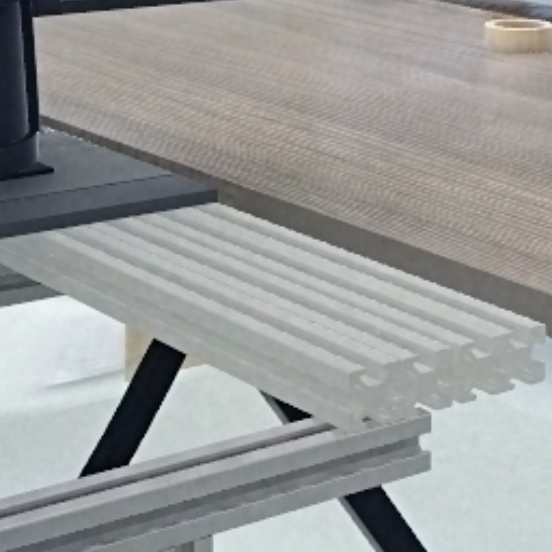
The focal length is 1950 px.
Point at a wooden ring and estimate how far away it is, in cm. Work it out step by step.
Location: (509, 35)
Opposite edges: (485, 36), (551, 36)
Apparent size = 551 - 485 = 66 px
True size: about 4.0 cm
Depth = focal length * true size / apparent size = 1950 * 4.0 / 66 = 118.2 cm
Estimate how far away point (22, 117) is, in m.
0.799
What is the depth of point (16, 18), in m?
0.789
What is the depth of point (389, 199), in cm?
81.8
